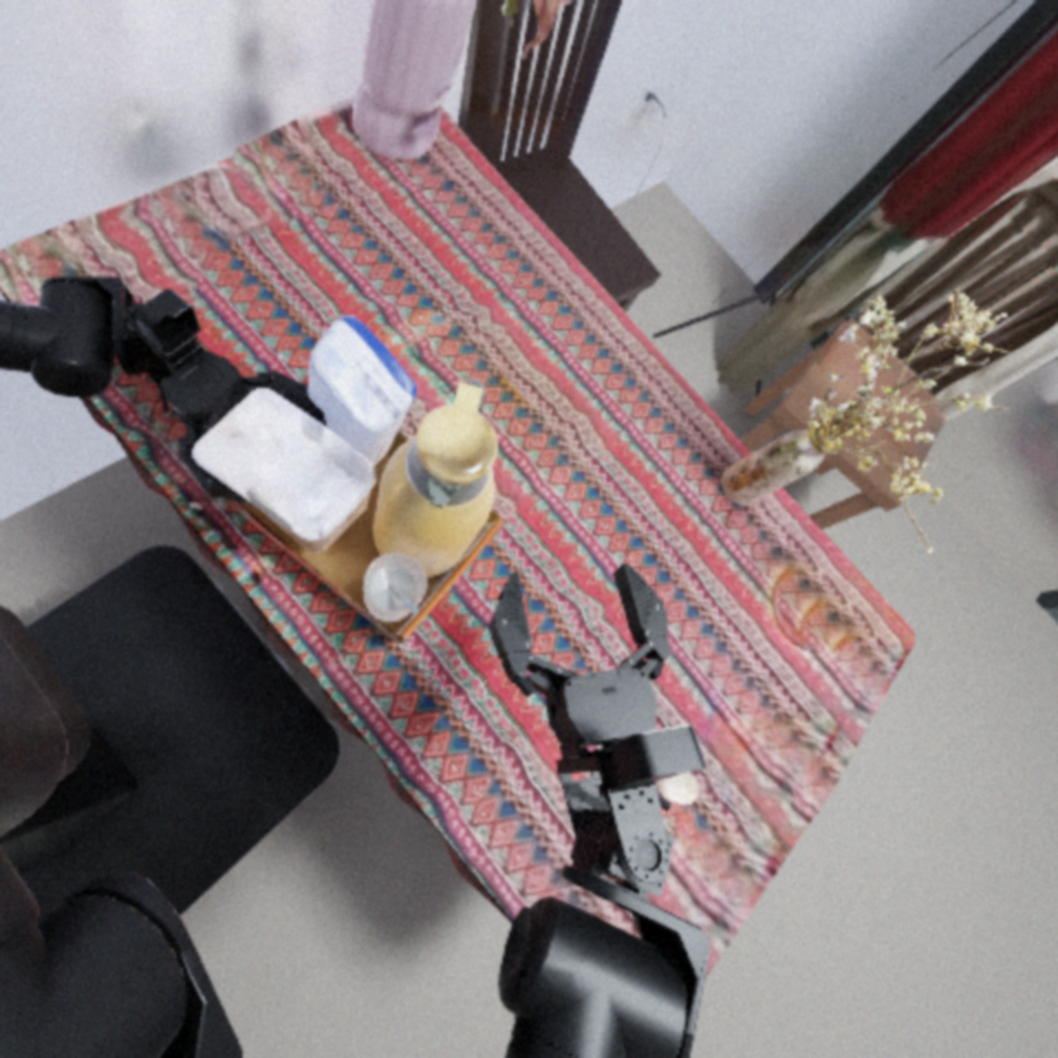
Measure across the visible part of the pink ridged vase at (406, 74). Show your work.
Physical size ≈ 14.4 cm
Edge pixels: (361, 67), (453, 82)
Size in the image = √((453 - 361)² + (82 - 67)²) = 93 px
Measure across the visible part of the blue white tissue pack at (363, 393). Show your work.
Physical size ≈ 13.7 cm
Edge pixels: (315, 345), (398, 428)
Size in the image = √((398 - 315)² + (428 - 345)²) = 117 px
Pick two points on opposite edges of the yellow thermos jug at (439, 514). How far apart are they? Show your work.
Physical size ≈ 12.1 cm
Edge pixels: (379, 489), (479, 531)
Size in the image = √((479 - 379)² + (531 - 489)²) = 108 px
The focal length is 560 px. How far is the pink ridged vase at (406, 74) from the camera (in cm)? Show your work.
Distance = focal length · physical size / size in the image = 560 · 14.4 / 93 = 86.7 cm
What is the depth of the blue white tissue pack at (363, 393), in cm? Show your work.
Distance = focal length · physical size / size in the image = 560 · 13.7 / 117 = 65.6 cm
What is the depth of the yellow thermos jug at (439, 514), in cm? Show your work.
Distance = focal length · physical size / size in the image = 560 · 12.1 / 108 = 62.7 cm
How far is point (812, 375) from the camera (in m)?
1.477
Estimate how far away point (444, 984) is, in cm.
128.3
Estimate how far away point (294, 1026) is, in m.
1.200
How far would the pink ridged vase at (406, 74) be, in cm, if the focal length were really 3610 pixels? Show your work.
Distance = focal length · physical size / size in the image = 3610 · 14.4 / 93 = 559.0 cm
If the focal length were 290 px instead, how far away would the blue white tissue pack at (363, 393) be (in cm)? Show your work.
Distance = focal length · physical size / size in the image = 290 · 13.7 / 117 = 34.0 cm
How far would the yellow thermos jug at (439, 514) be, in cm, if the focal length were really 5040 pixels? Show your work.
Distance = focal length · physical size / size in the image = 5040 · 12.1 / 108 = 564.7 cm
